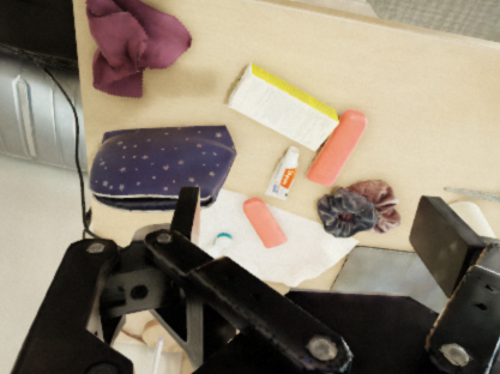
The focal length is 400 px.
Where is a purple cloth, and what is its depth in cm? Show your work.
Pixel: (161, 38)
Endpoints: (102, 92), (148, 4)
Size in the image = √((148 − 102)² + (92 − 4)²) = 99 px
Physical size ≈ 11.3 cm
Distance = focal length × physical size / size in the image = 400 × 11.3 / 99 = 45.7 cm
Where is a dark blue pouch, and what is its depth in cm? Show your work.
Pixel: (196, 155)
Endpoints: (90, 173), (231, 167)
Size in the image = √((231 − 90)² + (173 − 167)²) = 141 px
Physical size ≈ 18.1 cm
Distance = focal length × physical size / size in the image = 400 × 18.1 / 141 = 51.3 cm
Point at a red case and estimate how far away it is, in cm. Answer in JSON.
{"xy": [255, 218], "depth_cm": 64.6}
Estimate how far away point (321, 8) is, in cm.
45.7
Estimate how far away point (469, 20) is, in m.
1.150
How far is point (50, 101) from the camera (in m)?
1.147
